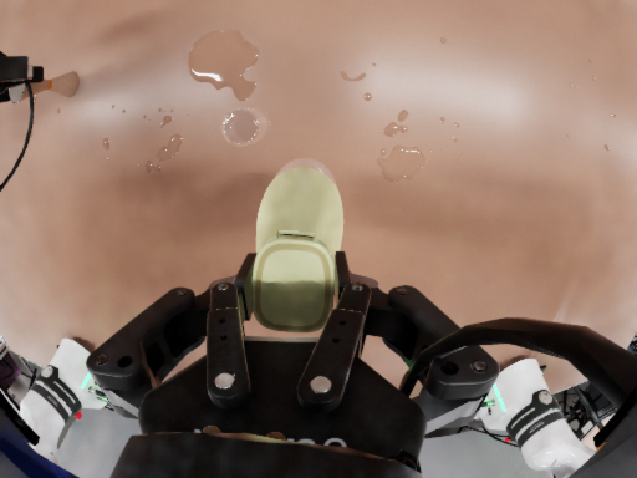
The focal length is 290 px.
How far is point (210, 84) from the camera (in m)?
0.32
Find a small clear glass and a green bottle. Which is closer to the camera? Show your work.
Small clear glass: pixel (250, 132), depth: about 28.7 cm
Green bottle: pixel (305, 294), depth: about 13.4 cm
Depths: 13.4 < 28.7
Answer: green bottle
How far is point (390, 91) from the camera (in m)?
0.32
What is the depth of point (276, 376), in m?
0.08
